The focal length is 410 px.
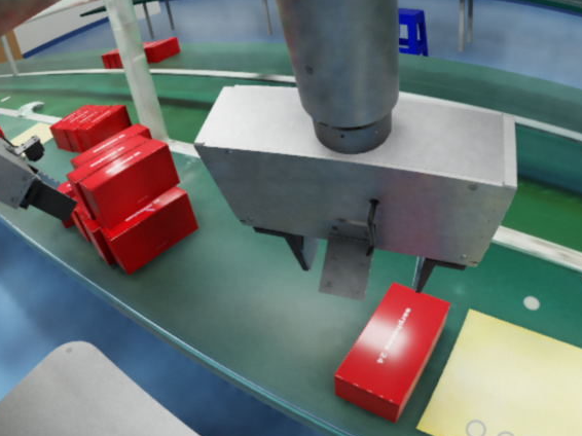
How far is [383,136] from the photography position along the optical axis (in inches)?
6.70

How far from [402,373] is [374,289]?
13.9 cm

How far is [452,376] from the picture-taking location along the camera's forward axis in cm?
34.7

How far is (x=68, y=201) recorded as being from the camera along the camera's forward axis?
1.466ft

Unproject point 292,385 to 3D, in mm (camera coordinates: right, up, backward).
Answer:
(2, -160, -368)

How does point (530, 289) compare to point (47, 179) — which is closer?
point (530, 289)

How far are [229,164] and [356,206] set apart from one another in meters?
0.067

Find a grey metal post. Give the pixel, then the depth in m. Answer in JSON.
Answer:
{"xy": [128, 43], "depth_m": 0.668}

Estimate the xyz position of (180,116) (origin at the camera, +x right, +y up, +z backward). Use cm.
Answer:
(-26.5, 24.6, -93.8)

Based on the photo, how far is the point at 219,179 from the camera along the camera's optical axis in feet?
0.721

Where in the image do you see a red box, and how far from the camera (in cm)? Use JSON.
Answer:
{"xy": [101, 161], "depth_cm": 50.6}

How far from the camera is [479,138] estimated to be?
0.545 ft

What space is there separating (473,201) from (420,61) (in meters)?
1.033

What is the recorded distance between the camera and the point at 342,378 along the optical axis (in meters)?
0.325

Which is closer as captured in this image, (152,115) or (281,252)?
(281,252)

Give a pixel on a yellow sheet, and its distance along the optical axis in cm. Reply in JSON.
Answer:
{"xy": [551, 385], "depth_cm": 31.7}

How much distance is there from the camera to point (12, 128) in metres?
1.147

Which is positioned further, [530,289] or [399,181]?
[530,289]

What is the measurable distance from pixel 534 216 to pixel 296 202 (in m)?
0.464

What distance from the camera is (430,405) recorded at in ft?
1.077
